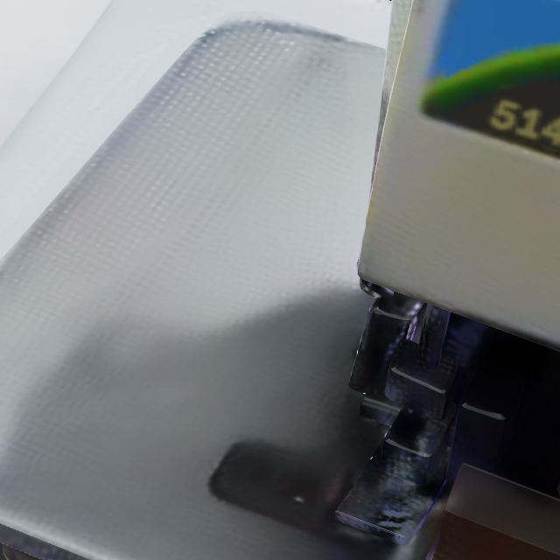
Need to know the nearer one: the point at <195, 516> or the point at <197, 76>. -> point at <195, 516>
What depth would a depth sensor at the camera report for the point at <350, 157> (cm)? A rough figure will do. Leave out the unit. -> 56
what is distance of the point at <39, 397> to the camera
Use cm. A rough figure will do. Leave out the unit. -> 48
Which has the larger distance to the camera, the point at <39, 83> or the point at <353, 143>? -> point at <39, 83>
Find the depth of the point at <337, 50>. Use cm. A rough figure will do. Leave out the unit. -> 60
